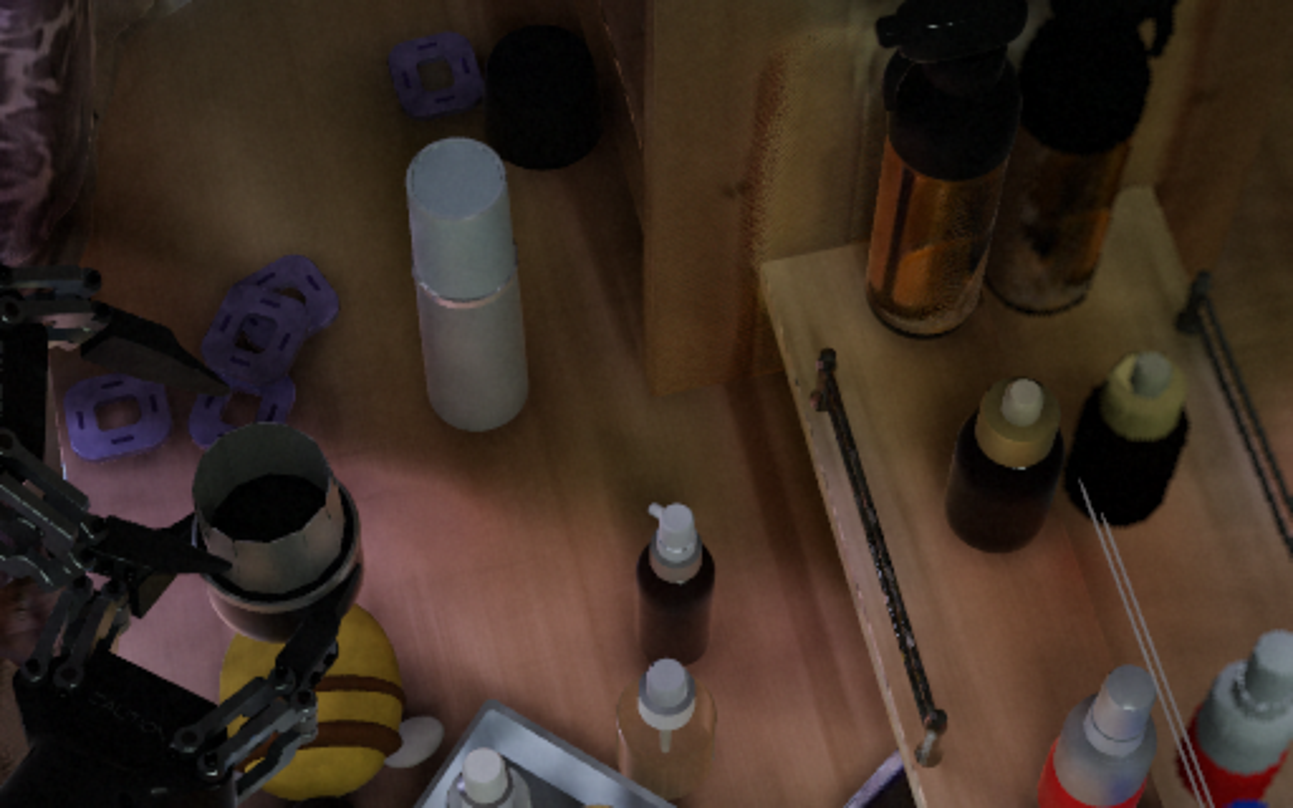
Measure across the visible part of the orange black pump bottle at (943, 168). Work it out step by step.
Physical size ≈ 4.9 cm
Opposite edges: (881, 166), (1004, 171)
Apparent size = sqrt((1004 - 881)^2 + (171 - 166)^2) = 123 px
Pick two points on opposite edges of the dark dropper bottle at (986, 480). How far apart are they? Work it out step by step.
Physical size ≈ 4.2 cm
Opposite edges: (949, 470), (1053, 499)
Apparent size = sqrt((1053 - 949)^2 + (499 - 470)^2) = 108 px
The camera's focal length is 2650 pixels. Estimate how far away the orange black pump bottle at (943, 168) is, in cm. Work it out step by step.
Distance from the camera = focal length * physical size / apparent size = 2650 * 4.9 / 123 = 105.6 cm
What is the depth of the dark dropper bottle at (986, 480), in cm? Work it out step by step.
Distance from the camera = focal length * physical size / apparent size = 2650 * 4.2 / 108 = 103.1 cm
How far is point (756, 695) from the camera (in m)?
1.162
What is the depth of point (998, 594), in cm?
107.6
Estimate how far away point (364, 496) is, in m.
1.209
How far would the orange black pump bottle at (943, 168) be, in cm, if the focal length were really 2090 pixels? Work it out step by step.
Distance from the camera = focal length * physical size / apparent size = 2090 * 4.9 / 123 = 83.3 cm
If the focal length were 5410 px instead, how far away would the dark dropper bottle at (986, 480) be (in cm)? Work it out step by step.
Distance from the camera = focal length * physical size / apparent size = 5410 * 4.2 / 108 = 210.4 cm
